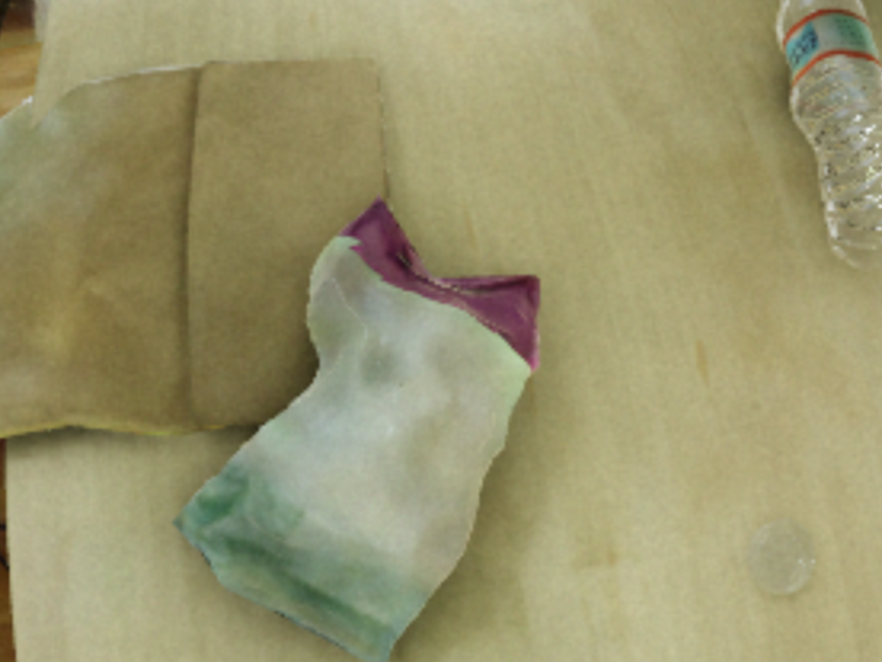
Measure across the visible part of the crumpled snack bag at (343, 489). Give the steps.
Physical size ≈ 12.3 cm
Opposite edges: (275, 613), (461, 278)
Apparent size = √((461 − 275)² + (613 − 278)²) = 383 px
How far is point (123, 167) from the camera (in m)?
0.28
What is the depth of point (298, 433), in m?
0.22
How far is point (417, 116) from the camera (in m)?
0.32
